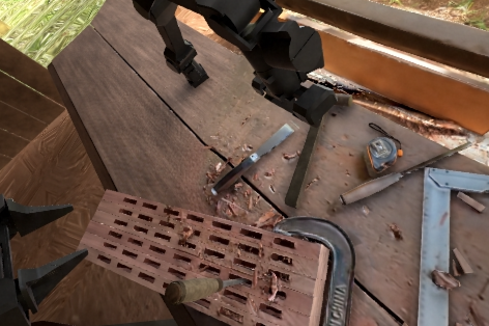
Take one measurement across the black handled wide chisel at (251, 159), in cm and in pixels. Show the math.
True size ≈ 24.1 cm
Endpoints: (212, 193), (290, 127)
Apparent size = √((290 − 212)² + (193 − 127)²) = 102 px
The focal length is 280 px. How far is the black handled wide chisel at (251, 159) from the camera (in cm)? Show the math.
Depth = focal length × true size / apparent size = 280 × 24.1 / 102 = 66.2 cm
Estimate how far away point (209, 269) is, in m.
0.549
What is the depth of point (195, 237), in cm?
55.8
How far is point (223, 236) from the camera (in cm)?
53.7
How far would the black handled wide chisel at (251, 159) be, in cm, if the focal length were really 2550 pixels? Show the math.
Depth = focal length × true size / apparent size = 2550 × 24.1 / 102 = 602.5 cm
